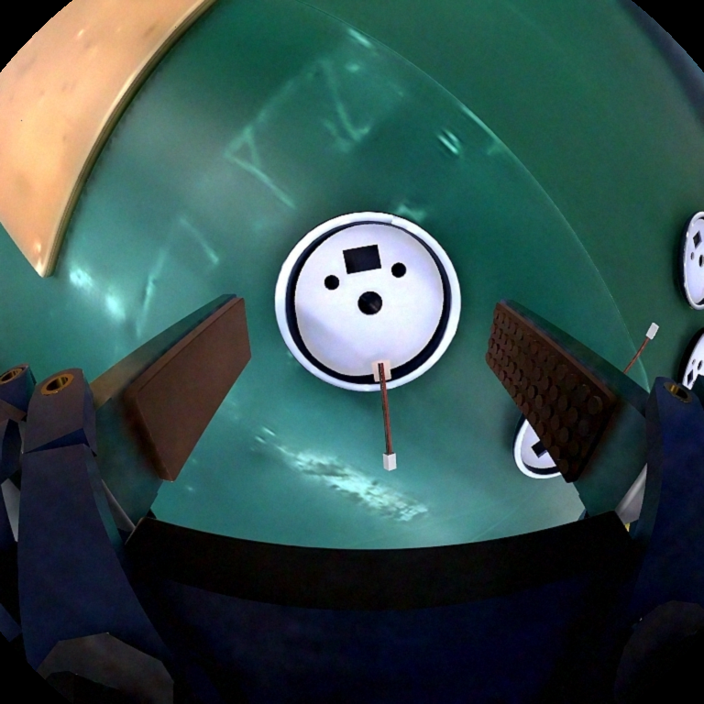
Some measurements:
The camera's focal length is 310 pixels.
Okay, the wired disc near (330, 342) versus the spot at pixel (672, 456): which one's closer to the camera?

The spot at pixel (672, 456).

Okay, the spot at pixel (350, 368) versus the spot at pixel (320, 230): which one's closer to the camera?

The spot at pixel (320, 230).

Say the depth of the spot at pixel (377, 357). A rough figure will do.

Its depth is about 5 in.

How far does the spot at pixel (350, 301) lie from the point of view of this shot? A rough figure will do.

4 in, roughly.

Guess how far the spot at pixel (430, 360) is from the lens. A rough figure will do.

It's 4 in away.

